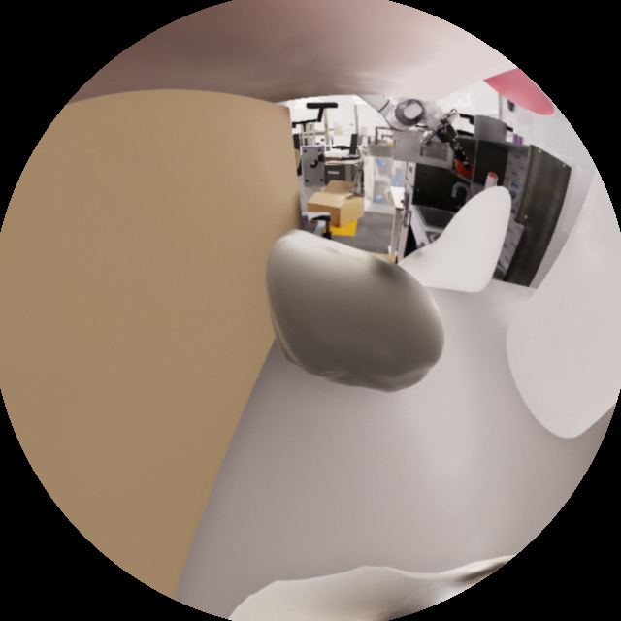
### Which is farther from the spot the photo was taken from, the point at x=202, y=425 or the grey pot at x=478, y=128? Format: JSON
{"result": "grey pot at x=478, y=128"}

### Is the point at x=157, y=165 more remote from the camera than the point at x=195, y=287? Format: JSON
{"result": false}

### The point at x=252, y=149 nearer to the lens than the point at x=155, y=501? Format: JSON
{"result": false}

### What depth would a depth sensor at the camera report for the point at x=384, y=279 (cm)? Format: JSON
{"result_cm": 7.2}

### How much distance separates the camera from the point at x=388, y=108 (cm)? Format: JSON
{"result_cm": 51.5}

